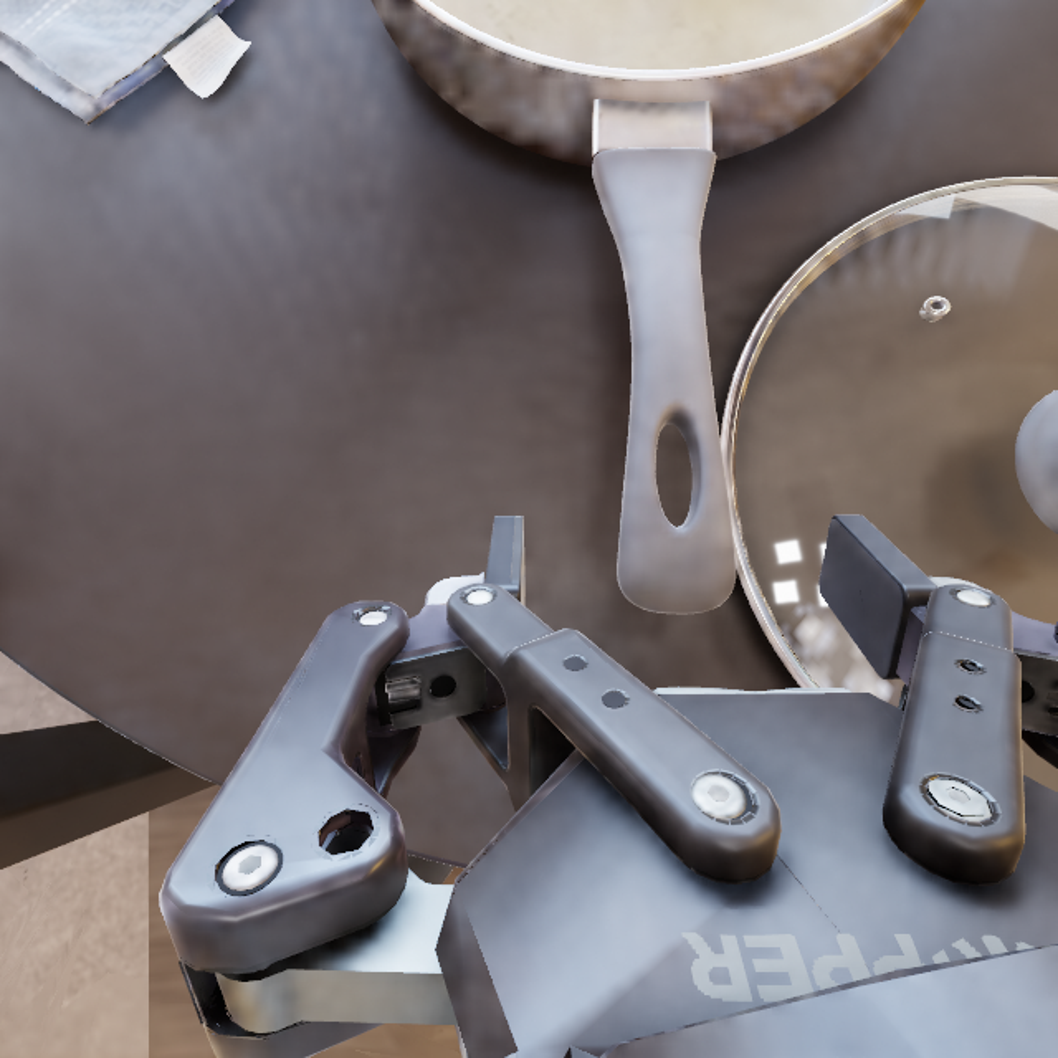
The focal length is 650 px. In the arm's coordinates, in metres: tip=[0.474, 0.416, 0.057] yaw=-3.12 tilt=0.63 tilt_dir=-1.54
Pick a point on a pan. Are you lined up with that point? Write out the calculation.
Pan: pixel (657, 81)
Spot straight below the gripper: (664, 537)
Offset right in the picture ≈ 0.009 m
Offset up in the picture ≈ 0.170 m
Picture right, in the arm's axes = (cos(yaw), sin(yaw)) = (cos(-3.12), sin(-3.12)) = (-1.000, -0.022)
Picture up, in the arm's axes = (-sin(yaw), cos(yaw)) = (0.022, -1.000)
Move = offset right × picture right + offset up × picture up = 0.009 × (-1.000, -0.022) + 0.170 × (0.022, -1.000) = (-0.005, -0.170) m
New position = tip + move = (0.474, 0.416) + (-0.005, -0.170) = (0.469, 0.246) m
Length of the move = √((-0.005)² + (-0.170)²) = 0.170 m
Lined up (within 0.02 m)? 0.170 ≥ 0.02, so no
